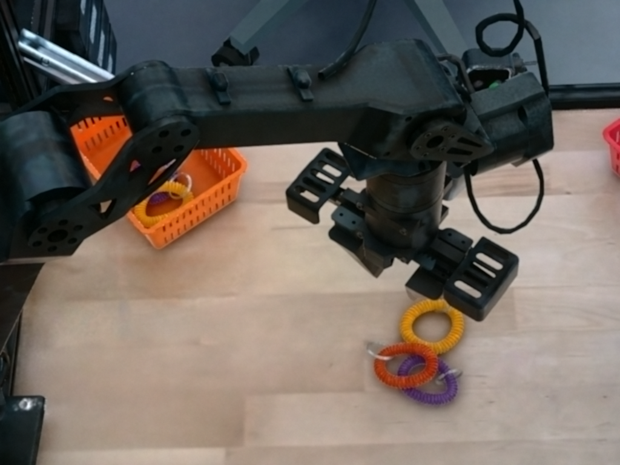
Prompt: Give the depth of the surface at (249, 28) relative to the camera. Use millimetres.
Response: 2219 mm

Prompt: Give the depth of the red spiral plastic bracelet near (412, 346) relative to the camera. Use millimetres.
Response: 1087 mm

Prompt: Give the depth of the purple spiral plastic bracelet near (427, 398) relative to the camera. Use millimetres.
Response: 1076 mm

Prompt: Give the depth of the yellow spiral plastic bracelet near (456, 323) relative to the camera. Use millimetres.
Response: 1102 mm

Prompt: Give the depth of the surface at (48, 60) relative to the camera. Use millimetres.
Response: 1168 mm

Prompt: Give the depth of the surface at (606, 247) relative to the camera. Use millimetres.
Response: 1144 mm

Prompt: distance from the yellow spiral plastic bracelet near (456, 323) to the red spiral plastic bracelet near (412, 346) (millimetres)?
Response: 46 mm

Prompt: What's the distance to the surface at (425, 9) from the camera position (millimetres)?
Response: 2198 mm

